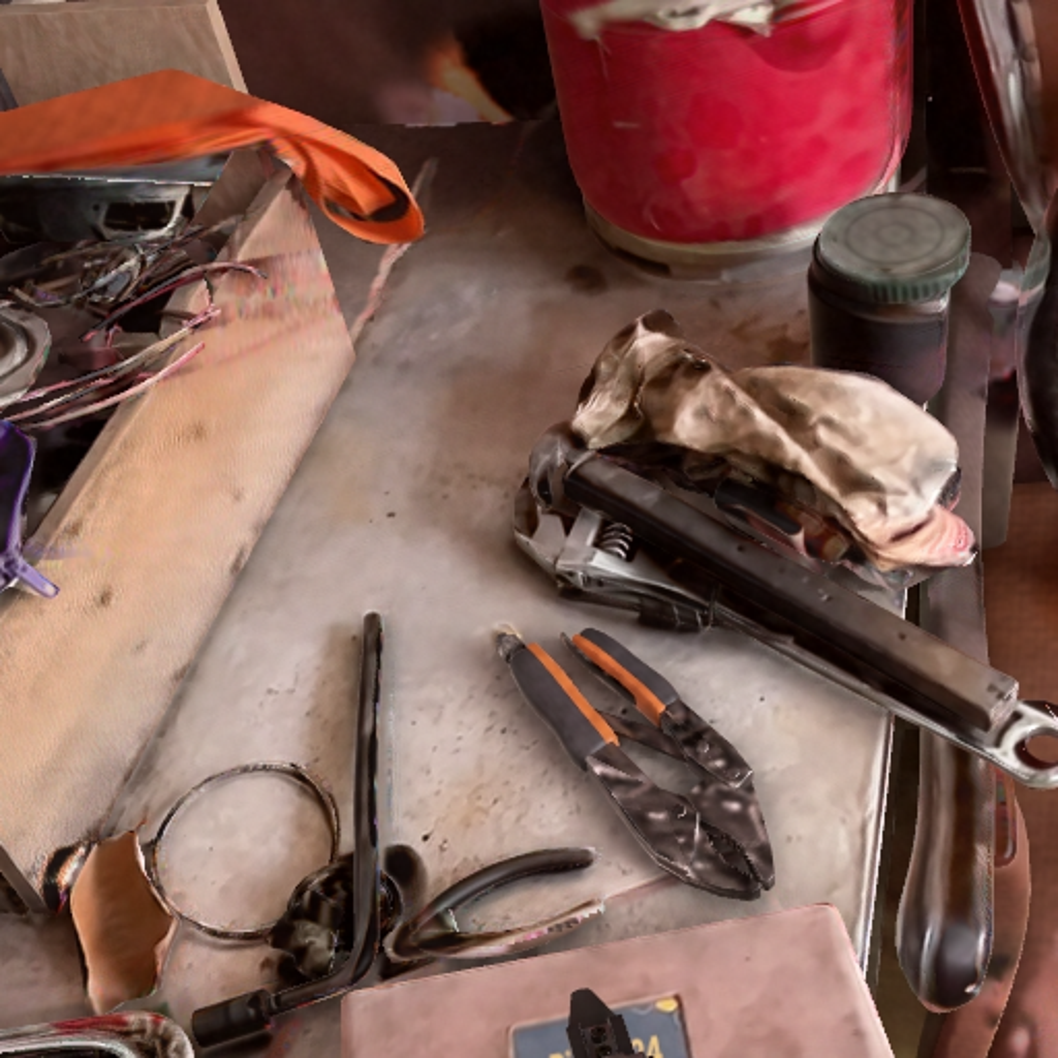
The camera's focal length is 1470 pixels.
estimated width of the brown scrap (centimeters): 6
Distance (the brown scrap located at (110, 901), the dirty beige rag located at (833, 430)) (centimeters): 48
